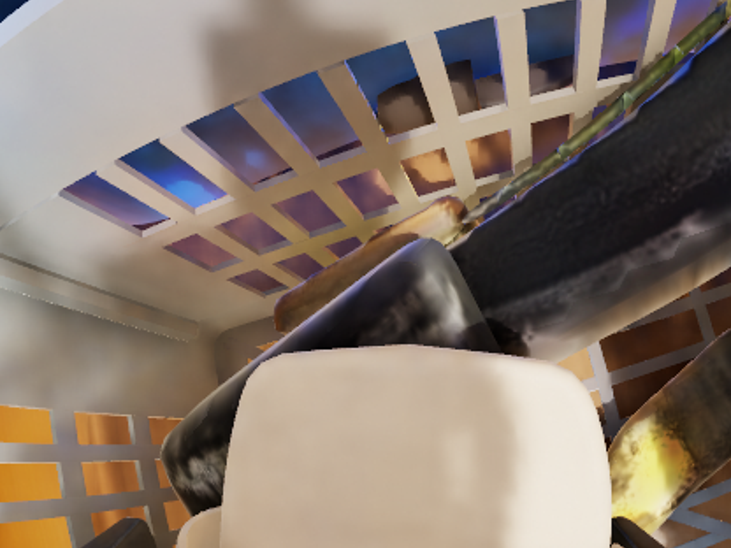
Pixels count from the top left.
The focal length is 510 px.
**From this vantage point, how far off is the white plastic basket at (20, 262)? Answer in a sentence.**
In this image, the depth of the white plastic basket at (20, 262) is roughly 10.6 cm.

**Give an estimate of the distance between the white plastic basket at (20, 262) and the spot at pixel (311, 99). Answer in a sentence.**
The segment joining the white plastic basket at (20, 262) and the spot at pixel (311, 99) has a length of 9.6 cm.

**Is the camera more than 20 cm away from the spot at pixel (215, 533)?**
no

**Between the spot at pixel (621, 60) and the spot at pixel (215, 533), how far is it? Answer in a sentence.**
The real-world distance between the spot at pixel (215, 533) and the spot at pixel (621, 60) is approximately 20.4 cm.

**From where the camera is, is the spot at pixel (81, 285) the more distant one compared to the spot at pixel (387, 11)?**
yes

